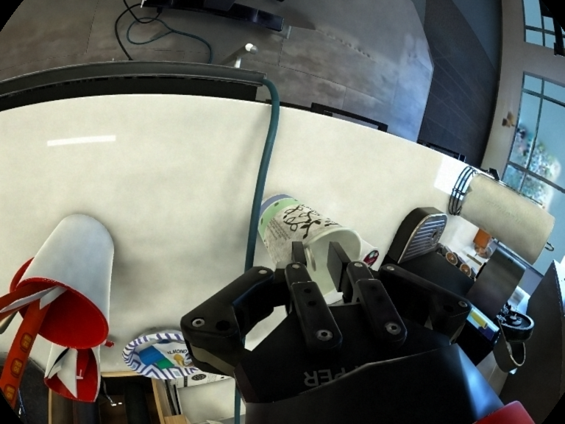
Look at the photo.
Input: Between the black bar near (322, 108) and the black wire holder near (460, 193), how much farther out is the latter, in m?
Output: 0.132 metres
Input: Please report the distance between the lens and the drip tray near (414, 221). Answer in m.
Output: 0.435 metres
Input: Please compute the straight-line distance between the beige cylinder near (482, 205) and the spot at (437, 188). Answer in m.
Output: 0.161 metres
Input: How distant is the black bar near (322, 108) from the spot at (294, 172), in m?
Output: 0.178 metres
